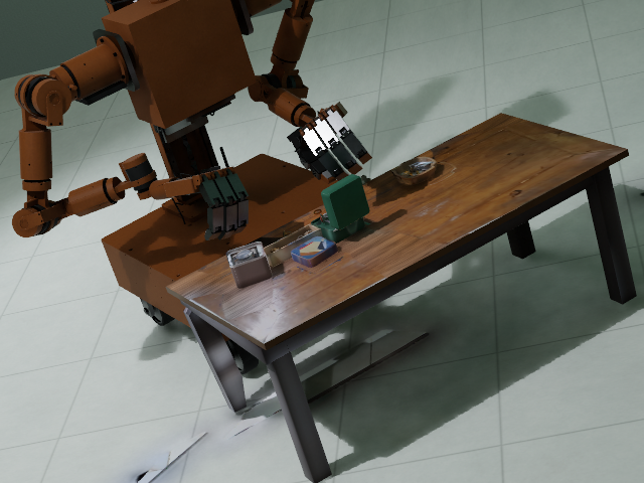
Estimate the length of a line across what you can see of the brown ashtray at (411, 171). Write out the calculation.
True size ≈ 11.1 cm
Opposite edges: (397, 179), (435, 160)
Size in pixels = √((435 − 397)² + (179 − 160)²) = 42 px
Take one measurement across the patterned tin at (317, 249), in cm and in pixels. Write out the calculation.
True size ≈ 10.0 cm
Opposite edges: (296, 261), (333, 241)
Size in pixels = √((333 − 296)² + (261 − 241)²) = 42 px
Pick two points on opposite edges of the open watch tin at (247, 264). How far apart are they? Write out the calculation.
True size ≈ 9.0 cm
Opposite edges: (231, 270), (267, 258)
Size in pixels = √((267 − 231)² + (270 − 258)²) = 38 px
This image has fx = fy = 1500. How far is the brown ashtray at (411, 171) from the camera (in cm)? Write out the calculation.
Depth = focal length × true size / size in pixels = 1500 × 11.1 / 42 = 396.4 cm
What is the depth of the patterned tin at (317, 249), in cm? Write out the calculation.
Depth = focal length × true size / size in pixels = 1500 × 10.0 / 42 = 357.1 cm
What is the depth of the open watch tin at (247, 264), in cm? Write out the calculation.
Depth = focal length × true size / size in pixels = 1500 × 9.0 / 38 = 355.3 cm
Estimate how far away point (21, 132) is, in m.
3.83
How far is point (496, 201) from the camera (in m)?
3.62
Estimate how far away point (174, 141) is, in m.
4.25
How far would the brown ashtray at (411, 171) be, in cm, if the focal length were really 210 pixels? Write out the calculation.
Depth = focal length × true size / size in pixels = 210 × 11.1 / 42 = 55.5 cm
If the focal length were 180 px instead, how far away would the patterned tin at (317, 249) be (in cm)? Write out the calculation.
Depth = focal length × true size / size in pixels = 180 × 10.0 / 42 = 42.9 cm
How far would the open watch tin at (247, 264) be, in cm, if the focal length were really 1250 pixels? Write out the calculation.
Depth = focal length × true size / size in pixels = 1250 × 9.0 / 38 = 296.1 cm
